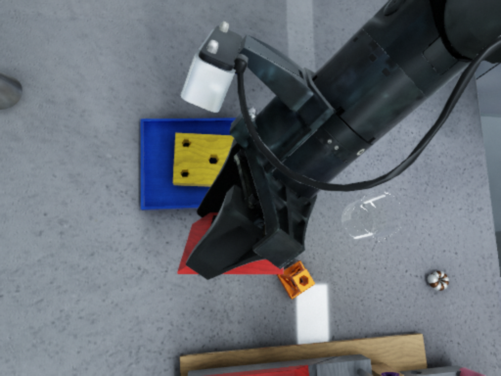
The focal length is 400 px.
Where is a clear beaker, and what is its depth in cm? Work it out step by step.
Pixel: (371, 215)
Edge pixels: (345, 231), (401, 204)
Size in pixels = √((401 - 345)² + (231 - 204)²) = 62 px
True size ≈ 7.0 cm
Depth = focal length · true size / size in pixels = 400 · 7.0 / 62 = 45.2 cm
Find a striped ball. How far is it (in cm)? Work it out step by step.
Pixel: (440, 279)
Edge pixels: (429, 285), (447, 276)
Size in pixels = √((447 - 429)² + (285 - 276)²) = 20 px
True size ≈ 2.3 cm
Depth = focal length · true size / size in pixels = 400 · 2.3 / 20 = 46.0 cm
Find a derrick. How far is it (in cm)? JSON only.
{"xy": [310, 283], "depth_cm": 39.6}
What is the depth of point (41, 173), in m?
0.43
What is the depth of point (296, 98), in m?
0.22
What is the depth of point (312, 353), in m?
0.41
